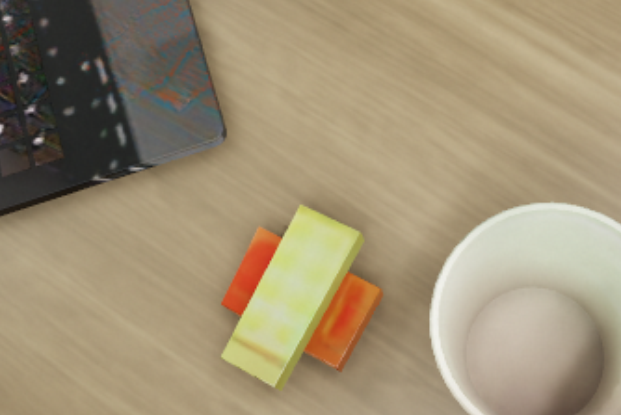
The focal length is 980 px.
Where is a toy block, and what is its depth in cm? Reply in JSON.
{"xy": [311, 278], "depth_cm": 46.1}
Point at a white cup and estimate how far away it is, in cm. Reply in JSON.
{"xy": [541, 287], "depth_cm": 48.3}
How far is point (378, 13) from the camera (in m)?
0.538
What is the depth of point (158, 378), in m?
0.485
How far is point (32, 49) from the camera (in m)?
0.530
